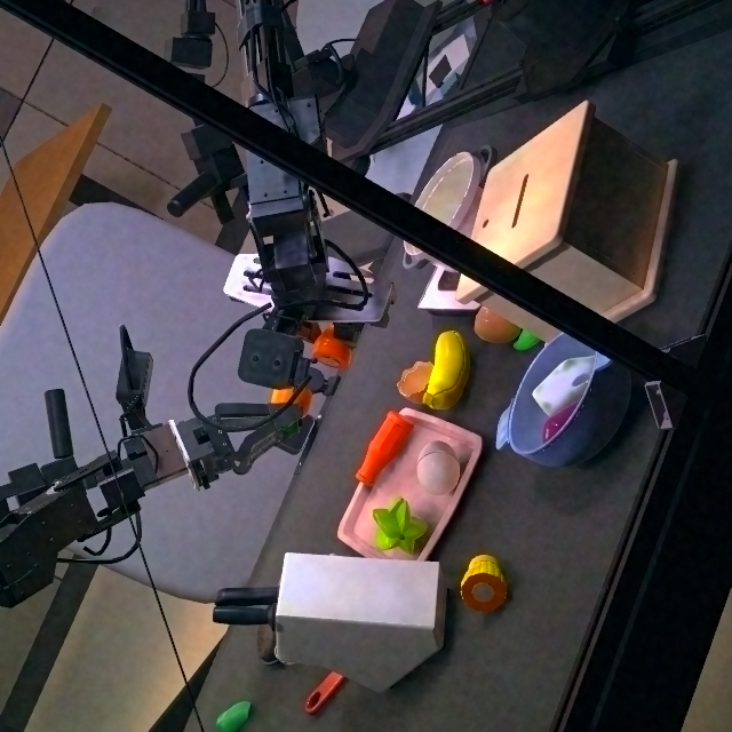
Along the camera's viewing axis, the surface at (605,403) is 1.49 meters out.
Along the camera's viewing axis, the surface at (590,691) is 1.37 meters out.
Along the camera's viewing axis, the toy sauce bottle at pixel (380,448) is 1.86 meters out.
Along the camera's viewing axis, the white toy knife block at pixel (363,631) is 1.59 meters out.
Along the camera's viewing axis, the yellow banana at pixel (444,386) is 1.79 meters out.
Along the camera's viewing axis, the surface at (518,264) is 1.57 meters out.
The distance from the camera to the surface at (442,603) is 1.62 meters.
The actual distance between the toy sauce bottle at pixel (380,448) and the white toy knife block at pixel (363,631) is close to 0.31 meters.
